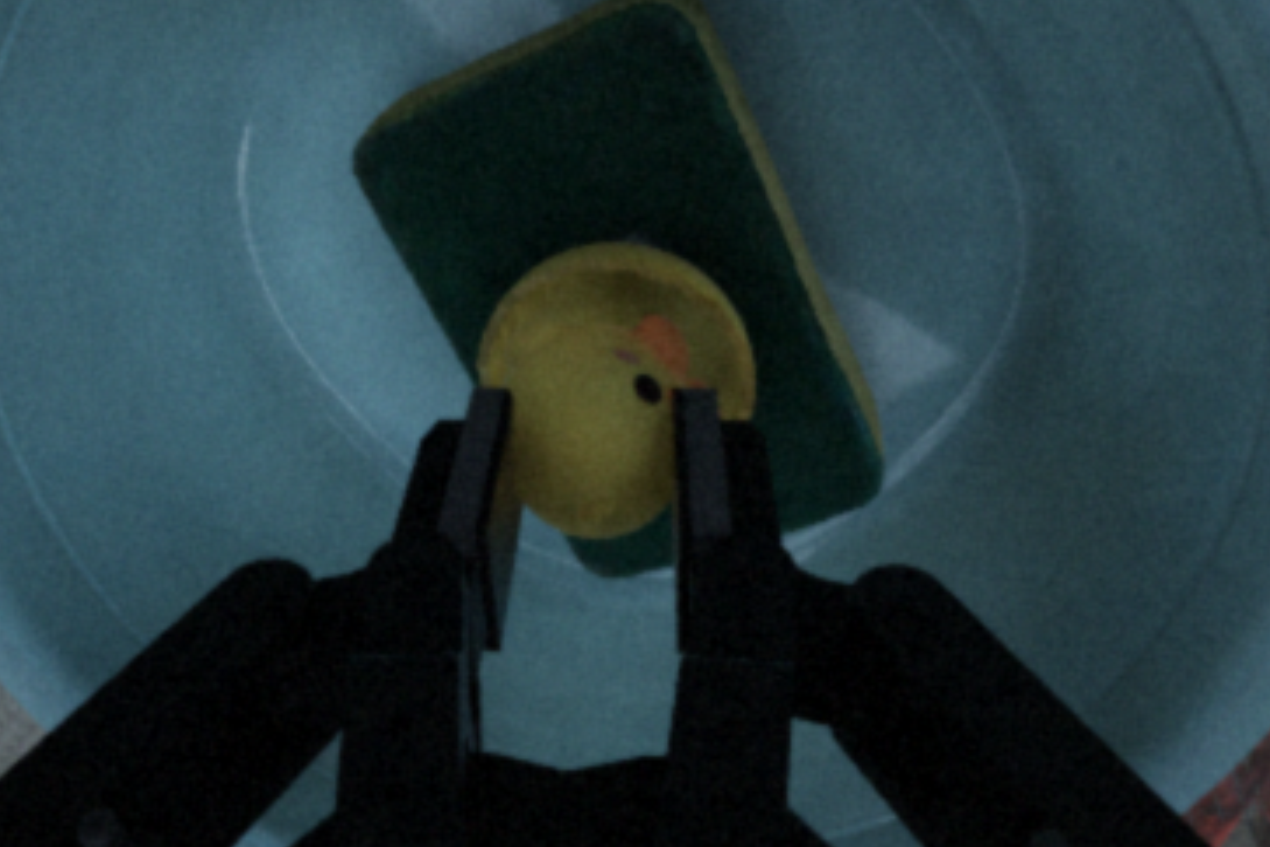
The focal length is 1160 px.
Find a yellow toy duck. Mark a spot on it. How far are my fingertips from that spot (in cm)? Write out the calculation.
Where the fingertips would meet: at (594, 461), depth: about 17.6 cm
Yellow toy duck: at (596, 488), depth: about 16.4 cm
Forward = object depth - fingertip depth = 16.4 - 17.6 = -1.2 cm
Right of the fingertips: about 0.1 cm
Down from the fingertips: about 0.2 cm
Total distance = sqrt(forward^2 + right^2 + down^2) = sqrt((-1.2)^2 + 0.1^2 + 0.2^2) = 1.2 cm
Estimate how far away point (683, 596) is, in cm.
15.0
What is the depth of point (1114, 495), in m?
0.21
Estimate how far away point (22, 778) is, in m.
0.10
